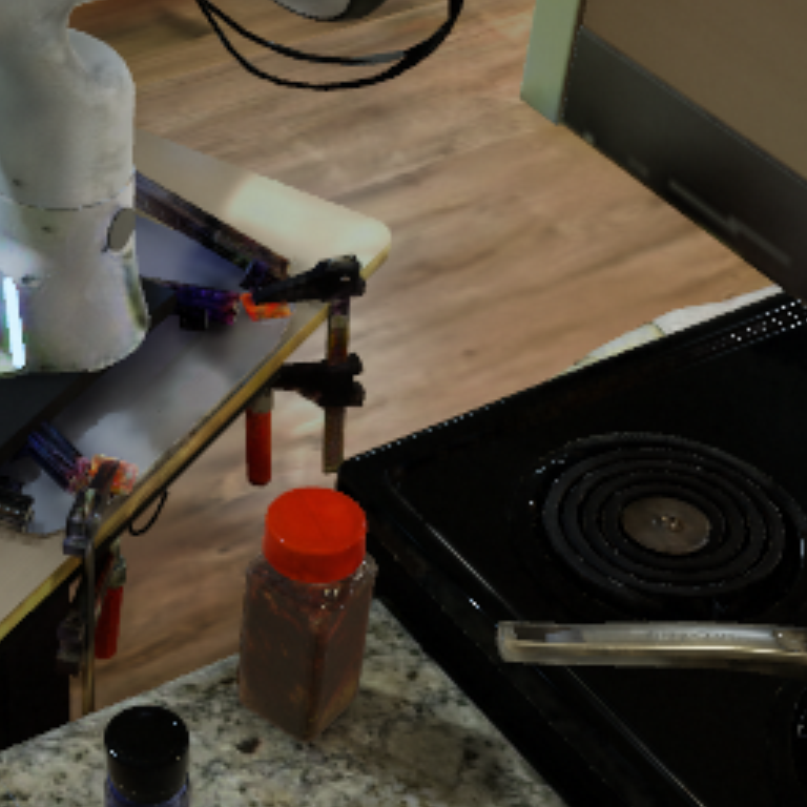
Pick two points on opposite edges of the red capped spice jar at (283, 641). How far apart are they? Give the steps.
Actual size ≈ 7.4 cm
Edge pixels: (239, 637), (365, 651)
Size in pixels = sqrt((365 - 239)^2 + (651 - 637)^2) = 127 px
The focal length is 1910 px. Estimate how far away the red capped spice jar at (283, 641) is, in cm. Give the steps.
Distance from the camera = focal length * actual size / size in pixels = 1910 * 7.4 / 127 = 111.3 cm
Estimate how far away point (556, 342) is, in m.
2.788
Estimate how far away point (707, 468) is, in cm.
120.9
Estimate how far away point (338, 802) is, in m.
1.088
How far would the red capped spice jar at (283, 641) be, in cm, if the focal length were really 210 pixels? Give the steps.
Distance from the camera = focal length * actual size / size in pixels = 210 * 7.4 / 127 = 12.2 cm
